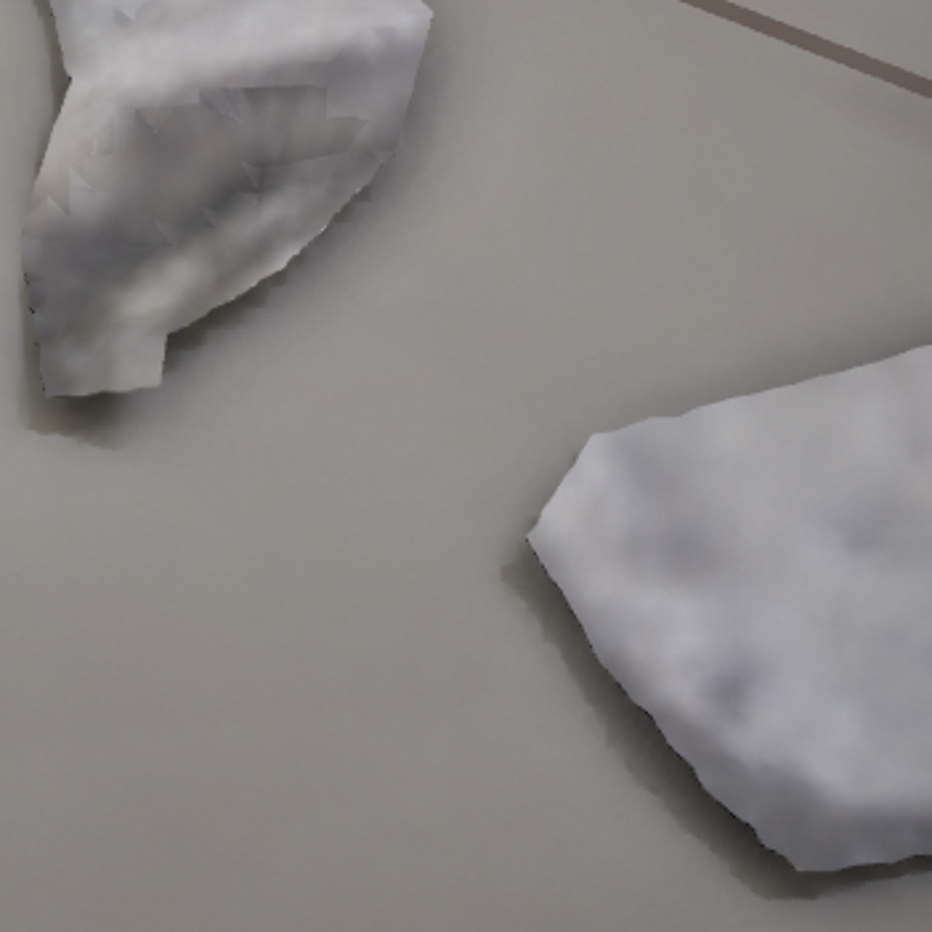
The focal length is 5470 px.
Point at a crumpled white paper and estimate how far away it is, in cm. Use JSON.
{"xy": [256, 49], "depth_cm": 77.5}
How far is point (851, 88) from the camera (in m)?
0.791
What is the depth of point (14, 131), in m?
0.785
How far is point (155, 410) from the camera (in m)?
0.764
